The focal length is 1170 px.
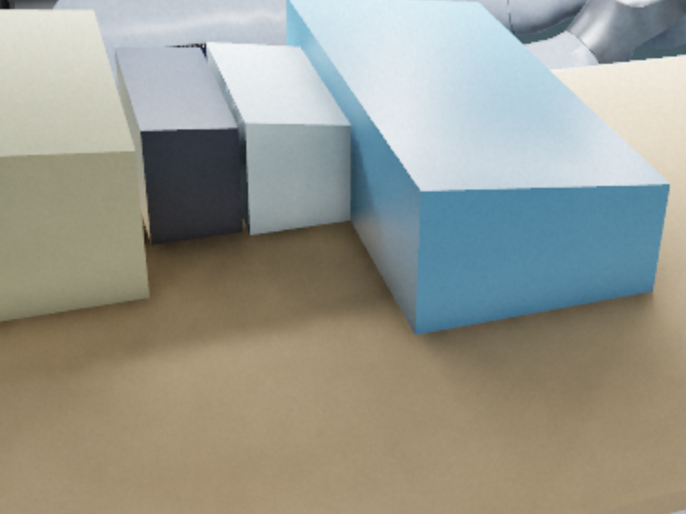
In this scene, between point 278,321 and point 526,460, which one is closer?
point 526,460

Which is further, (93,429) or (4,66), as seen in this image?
(4,66)

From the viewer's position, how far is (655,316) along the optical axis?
0.635 metres

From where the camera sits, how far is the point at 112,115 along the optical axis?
633 millimetres

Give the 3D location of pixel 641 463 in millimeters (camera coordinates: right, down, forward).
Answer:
(138, 96, 538)

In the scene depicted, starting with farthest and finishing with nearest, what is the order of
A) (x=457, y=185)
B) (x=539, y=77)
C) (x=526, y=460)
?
(x=539, y=77)
(x=457, y=185)
(x=526, y=460)

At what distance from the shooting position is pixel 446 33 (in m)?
0.773

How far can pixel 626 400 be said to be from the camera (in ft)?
1.889

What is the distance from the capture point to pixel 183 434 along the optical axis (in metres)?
0.559

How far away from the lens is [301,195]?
0.700 meters

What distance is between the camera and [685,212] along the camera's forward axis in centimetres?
72.8

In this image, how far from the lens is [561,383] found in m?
0.587

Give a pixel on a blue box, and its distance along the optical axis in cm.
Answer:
[440, 185], 58.1 cm

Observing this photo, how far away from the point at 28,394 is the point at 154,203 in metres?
0.143

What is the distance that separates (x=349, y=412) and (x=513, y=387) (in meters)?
0.084

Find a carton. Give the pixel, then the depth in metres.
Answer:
(19, 155), 0.586 metres

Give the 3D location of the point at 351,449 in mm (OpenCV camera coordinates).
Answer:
(4, 89, 549)

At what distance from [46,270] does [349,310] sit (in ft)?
0.521

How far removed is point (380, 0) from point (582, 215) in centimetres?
27.6
